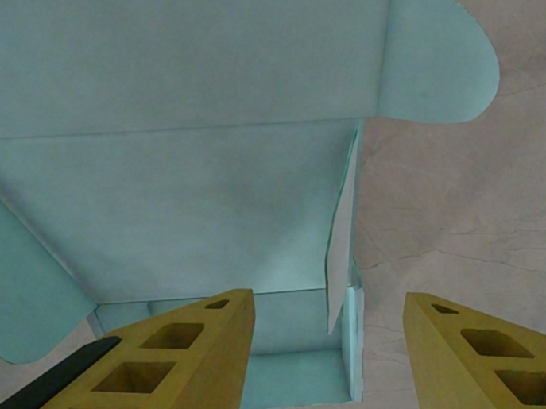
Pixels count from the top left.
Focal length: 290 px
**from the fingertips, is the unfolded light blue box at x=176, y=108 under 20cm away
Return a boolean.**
True

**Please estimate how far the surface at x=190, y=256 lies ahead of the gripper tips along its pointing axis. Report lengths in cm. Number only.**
4.1

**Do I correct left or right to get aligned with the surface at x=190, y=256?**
left

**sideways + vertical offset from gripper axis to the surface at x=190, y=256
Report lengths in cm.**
left: 6.3; down: 1.5

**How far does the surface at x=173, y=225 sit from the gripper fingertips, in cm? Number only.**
7.4

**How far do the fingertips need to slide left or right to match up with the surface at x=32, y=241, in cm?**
left: 12.1

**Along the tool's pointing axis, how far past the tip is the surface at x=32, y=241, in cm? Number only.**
2.8

